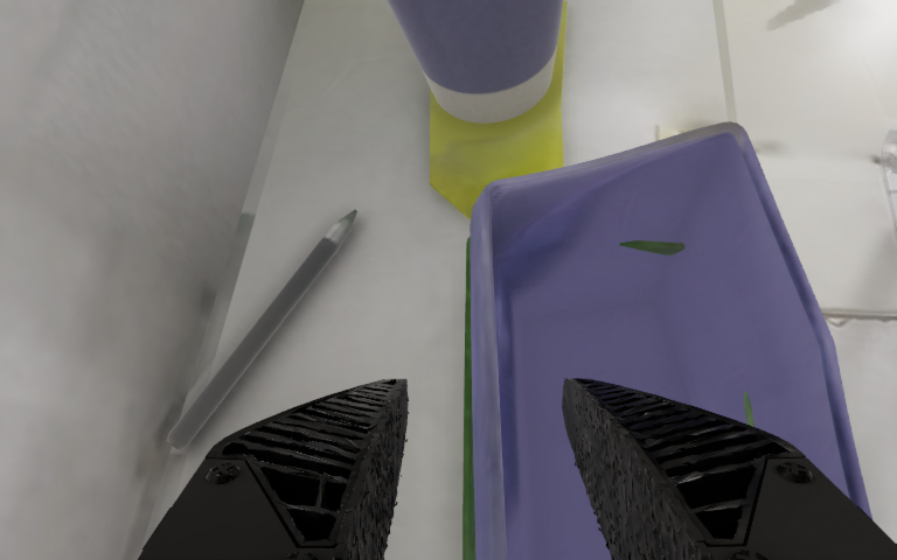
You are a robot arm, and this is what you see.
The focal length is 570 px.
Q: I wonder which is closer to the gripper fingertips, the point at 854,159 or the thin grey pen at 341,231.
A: The thin grey pen at 341,231
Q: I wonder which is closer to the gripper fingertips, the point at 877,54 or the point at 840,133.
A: The point at 840,133
